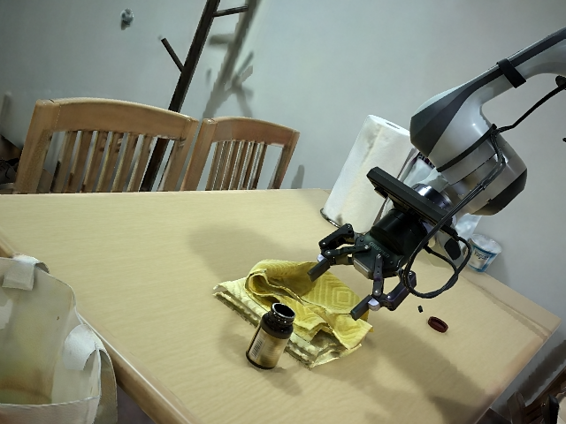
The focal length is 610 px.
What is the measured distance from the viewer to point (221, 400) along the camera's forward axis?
2.439ft

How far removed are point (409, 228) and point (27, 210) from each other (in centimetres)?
60.3

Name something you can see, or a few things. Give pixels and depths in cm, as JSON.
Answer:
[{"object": "chair", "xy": [103, 117], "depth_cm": 135.1}, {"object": "dark brown bottle", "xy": [259, 355], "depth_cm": 83.0}]

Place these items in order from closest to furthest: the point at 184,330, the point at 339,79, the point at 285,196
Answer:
the point at 184,330 → the point at 285,196 → the point at 339,79

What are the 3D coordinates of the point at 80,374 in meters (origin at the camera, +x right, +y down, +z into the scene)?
(-0.241, 0.192, 0.721)

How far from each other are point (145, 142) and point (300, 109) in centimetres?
74.2

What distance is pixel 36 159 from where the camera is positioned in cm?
122.1

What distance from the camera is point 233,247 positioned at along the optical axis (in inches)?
46.43

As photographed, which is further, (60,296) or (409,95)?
(409,95)

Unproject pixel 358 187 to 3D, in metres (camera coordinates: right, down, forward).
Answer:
(0.190, -0.061, 1.530)

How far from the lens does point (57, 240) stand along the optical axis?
93.0 centimetres

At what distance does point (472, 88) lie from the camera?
2.663 ft

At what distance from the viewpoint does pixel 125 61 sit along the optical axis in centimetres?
251.4

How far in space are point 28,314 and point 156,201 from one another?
452 mm

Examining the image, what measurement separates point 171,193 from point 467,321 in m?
0.704

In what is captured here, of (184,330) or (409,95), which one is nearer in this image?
(184,330)

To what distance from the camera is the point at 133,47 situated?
2484mm

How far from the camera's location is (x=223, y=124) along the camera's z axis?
1689 mm
